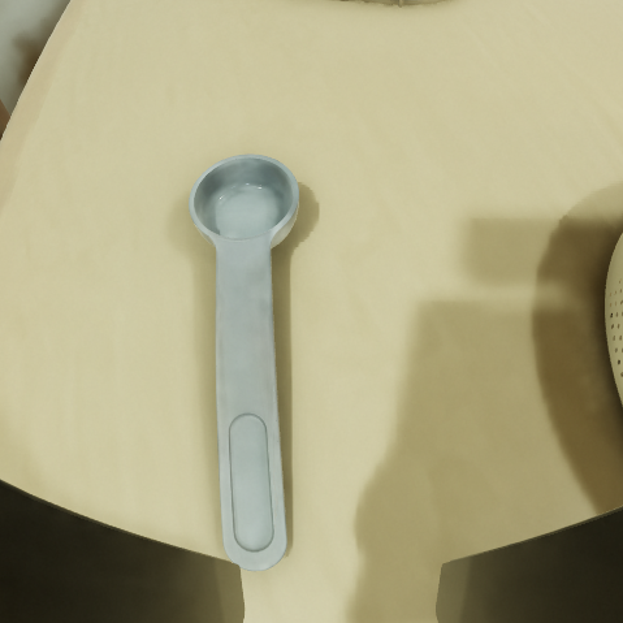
distance the point at <44, 338> to the scoop at pixel <239, 203> (inches) = 3.7
viewer distance to the scoop at pixel <239, 203> (inches) = 7.8
the point at <347, 609> vs the point at <362, 99> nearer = point at <347, 609>
distance camera to the point at <44, 338> (inches) = 6.8
depth separation the point at <424, 530> to the point at <610, 17> (inches) = 7.0
the point at <275, 527> camera depth (inches) = 5.3
the point at <347, 609> to the point at <308, 298> dist (inches) = 4.2
